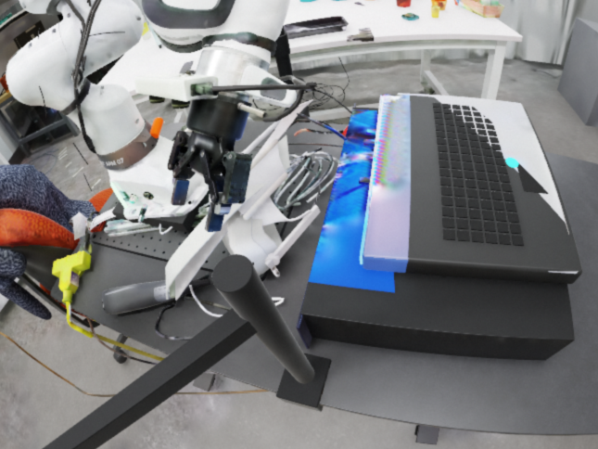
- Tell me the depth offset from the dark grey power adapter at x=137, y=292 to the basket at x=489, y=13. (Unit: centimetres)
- 55 centimeters
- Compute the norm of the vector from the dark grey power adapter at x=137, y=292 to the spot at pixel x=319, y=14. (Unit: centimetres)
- 132 centimeters
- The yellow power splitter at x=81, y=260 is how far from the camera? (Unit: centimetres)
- 60 centimeters
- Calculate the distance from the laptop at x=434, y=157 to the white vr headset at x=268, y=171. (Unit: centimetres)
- 26 centimeters
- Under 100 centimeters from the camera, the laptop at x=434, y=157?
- yes
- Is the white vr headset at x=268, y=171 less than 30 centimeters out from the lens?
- no
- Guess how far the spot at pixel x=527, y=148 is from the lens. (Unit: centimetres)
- 46 centimeters
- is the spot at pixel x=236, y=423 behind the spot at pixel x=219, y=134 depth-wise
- yes
